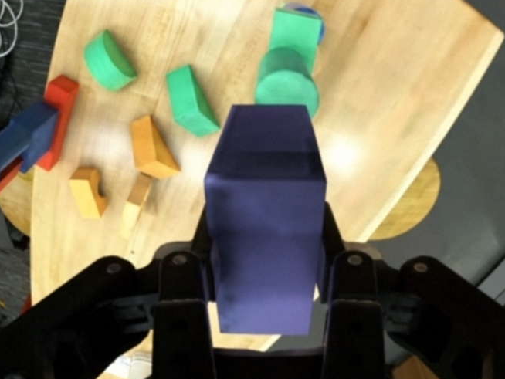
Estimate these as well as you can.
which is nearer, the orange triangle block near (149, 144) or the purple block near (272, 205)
The purple block
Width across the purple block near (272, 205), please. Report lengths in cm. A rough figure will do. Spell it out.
Four centimetres
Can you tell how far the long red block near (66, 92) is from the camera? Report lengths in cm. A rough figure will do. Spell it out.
Forty-three centimetres
